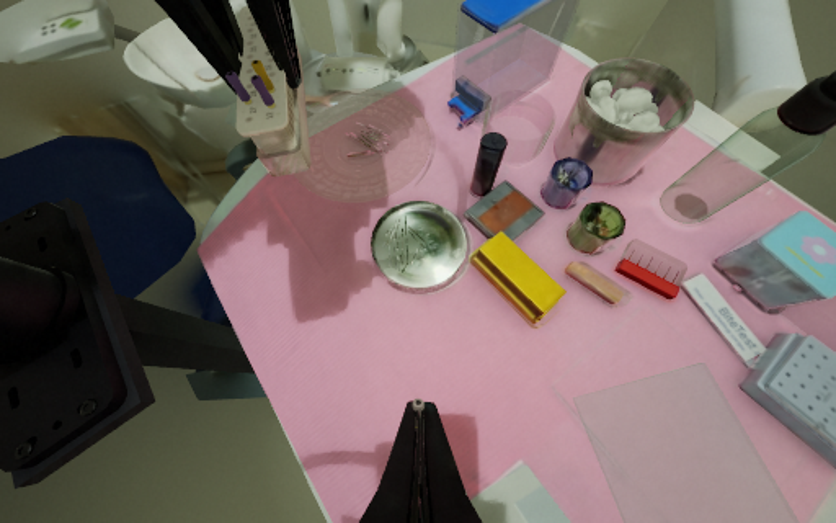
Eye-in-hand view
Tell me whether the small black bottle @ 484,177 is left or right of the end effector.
right
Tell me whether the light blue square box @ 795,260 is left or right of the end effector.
right
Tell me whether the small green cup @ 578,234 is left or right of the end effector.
right
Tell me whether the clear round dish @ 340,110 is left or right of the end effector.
left
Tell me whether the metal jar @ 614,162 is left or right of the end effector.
right
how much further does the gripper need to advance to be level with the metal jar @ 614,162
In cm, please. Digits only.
17.4
